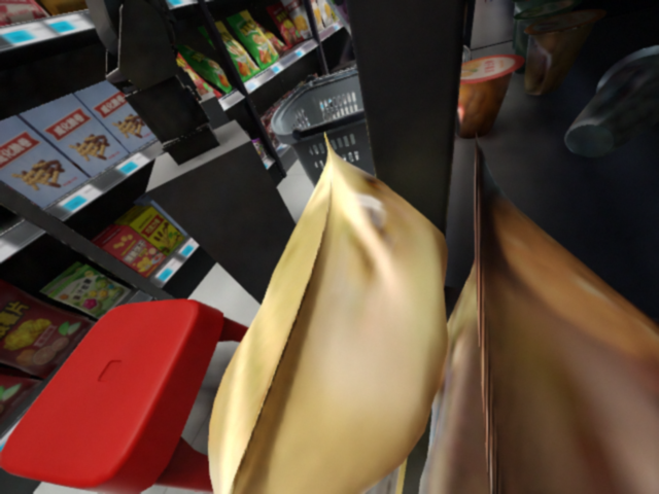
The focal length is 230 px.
Q: distance between the gold snack bag at pixel (302,391) and the jelly cup at pixel (638,99) (inches)? Digits only.
15.9

Q: distance between the red chip bag at pixel (290,36) and the red plastic stool at pixel (131,371) (inches)? Digits only.
67.7

Q: distance between the surface at (246,222) and the green chip bag at pixel (264,53) (inches)? Digits only.
44.6

